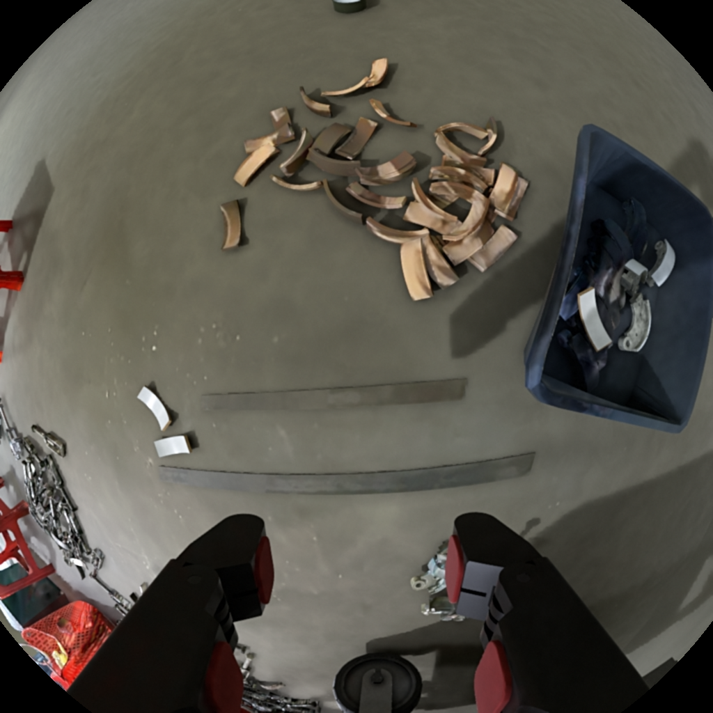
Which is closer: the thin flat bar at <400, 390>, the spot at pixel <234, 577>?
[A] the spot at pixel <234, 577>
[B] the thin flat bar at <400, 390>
A
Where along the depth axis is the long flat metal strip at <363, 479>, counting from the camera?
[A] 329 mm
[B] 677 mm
A
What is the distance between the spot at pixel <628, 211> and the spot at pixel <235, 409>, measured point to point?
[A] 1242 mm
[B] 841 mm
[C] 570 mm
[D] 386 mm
C
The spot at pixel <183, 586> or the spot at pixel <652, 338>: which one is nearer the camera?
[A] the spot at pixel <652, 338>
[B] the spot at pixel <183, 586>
B
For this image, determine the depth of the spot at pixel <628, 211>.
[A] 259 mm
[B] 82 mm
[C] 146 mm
A
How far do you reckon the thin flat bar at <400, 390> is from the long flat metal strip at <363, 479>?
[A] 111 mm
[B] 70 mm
A
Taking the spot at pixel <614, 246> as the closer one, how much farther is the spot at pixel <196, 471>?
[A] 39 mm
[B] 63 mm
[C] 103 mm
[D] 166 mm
C
